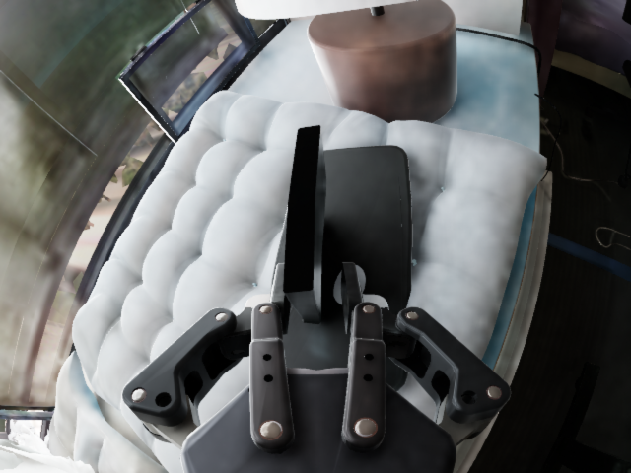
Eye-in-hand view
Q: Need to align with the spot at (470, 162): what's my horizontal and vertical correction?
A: 123 mm right / 58 mm up
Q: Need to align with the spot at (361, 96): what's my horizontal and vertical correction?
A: 45 mm right / 104 mm up
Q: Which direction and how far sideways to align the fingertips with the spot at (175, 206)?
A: 160 mm left
